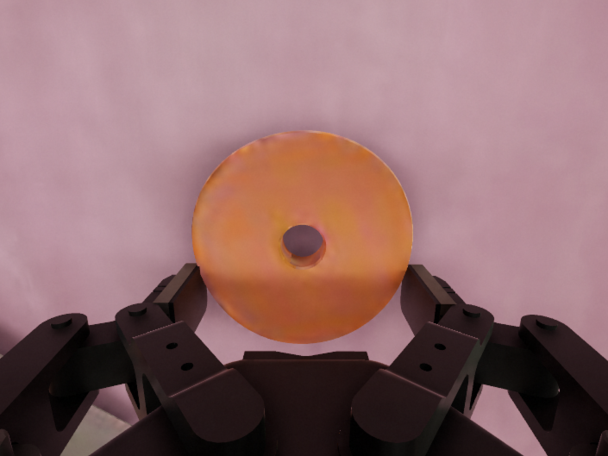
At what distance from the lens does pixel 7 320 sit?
0.17 metres

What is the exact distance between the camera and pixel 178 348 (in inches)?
3.04

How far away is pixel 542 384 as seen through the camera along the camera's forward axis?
95 millimetres

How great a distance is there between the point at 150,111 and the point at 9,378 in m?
0.11

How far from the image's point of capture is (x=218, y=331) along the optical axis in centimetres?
17.6

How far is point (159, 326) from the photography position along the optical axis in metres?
0.10

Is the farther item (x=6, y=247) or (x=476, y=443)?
(x=6, y=247)

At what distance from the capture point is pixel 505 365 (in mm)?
97

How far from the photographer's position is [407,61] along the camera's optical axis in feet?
0.46

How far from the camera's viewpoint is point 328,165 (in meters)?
0.13

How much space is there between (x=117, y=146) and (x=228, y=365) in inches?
4.54

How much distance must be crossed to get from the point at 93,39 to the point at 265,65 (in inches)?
2.74

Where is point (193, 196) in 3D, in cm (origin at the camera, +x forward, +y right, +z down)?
(15.6, -5.0, -1.4)

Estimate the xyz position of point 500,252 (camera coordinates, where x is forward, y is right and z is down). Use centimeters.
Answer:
(16.5, 9.4, 1.2)

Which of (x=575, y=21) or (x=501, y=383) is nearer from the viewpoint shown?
(x=501, y=383)

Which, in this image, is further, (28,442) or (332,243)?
(332,243)

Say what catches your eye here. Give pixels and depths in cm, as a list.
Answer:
- orange disc (280, 283): 14.0 cm

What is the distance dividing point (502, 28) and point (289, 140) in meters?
0.10
